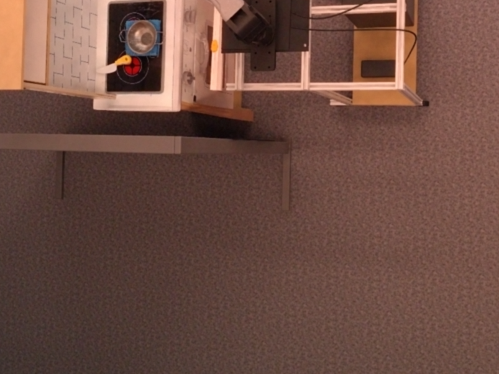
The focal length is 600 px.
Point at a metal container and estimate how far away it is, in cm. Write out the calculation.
Pixel: (146, 38)
Edge pixels: (133, 23), (150, 50)
Size in pixels = sqrt((150 - 133)^2 + (50 - 23)^2) = 32 px
Actual size: about 9.7 cm
Depth = focal length * actual size / size in pixels = 600 * 9.7 / 32 = 181.9 cm
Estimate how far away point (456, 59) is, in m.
2.159
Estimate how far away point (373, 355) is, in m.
2.211
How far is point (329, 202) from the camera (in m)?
2.273
